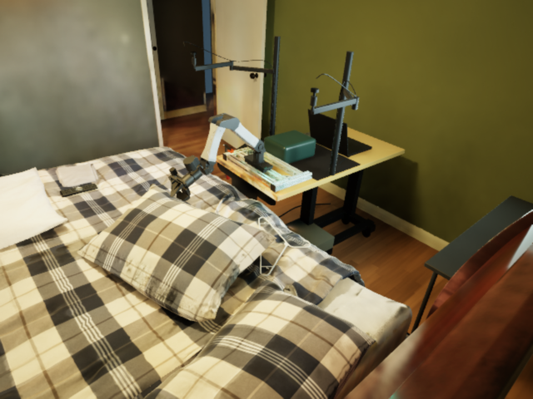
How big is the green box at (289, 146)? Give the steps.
Actual size ≈ 30.7 cm
Opposite edges: (267, 152), (315, 140)
Apparent size = sqrt((315 - 267)^2 + (152 - 140)^2) = 49 px
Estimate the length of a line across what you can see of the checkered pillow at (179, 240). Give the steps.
Actual size ≈ 41.5 cm
Opposite edges: (145, 295), (200, 208)
Apparent size = sqrt((200 - 145)^2 + (295 - 208)^2) = 103 px
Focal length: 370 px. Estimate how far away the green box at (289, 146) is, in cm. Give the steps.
Depth = focal length * actual size / apparent size = 370 * 30.7 / 49 = 231.8 cm
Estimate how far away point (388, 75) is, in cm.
264.1
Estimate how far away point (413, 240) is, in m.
2.85
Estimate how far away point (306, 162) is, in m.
2.28
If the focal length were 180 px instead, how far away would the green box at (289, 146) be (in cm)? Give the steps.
Depth = focal length * actual size / apparent size = 180 * 30.7 / 49 = 112.8 cm
